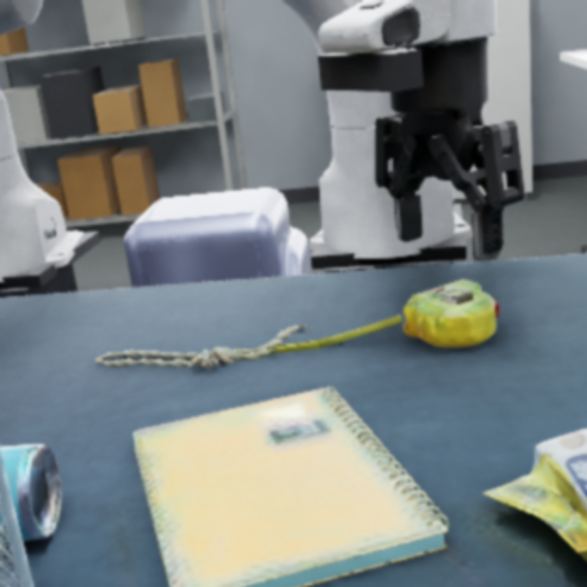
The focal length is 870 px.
Grasp planning: width of the tape measure at (x=450, y=313)?
Options: 0.081 metres | 0.168 metres
Answer: 0.081 metres
I want to know how far the tape measure at (x=450, y=313) is from the camera.
Options: 0.407 metres | 0.698 metres | 0.237 metres
Answer: 0.698 metres
As seen in the photo, which lies farther from the camera: the yellow spiral notebook or the mesh container at (x=5, y=501)?
Options: the yellow spiral notebook | the mesh container
Answer: the yellow spiral notebook
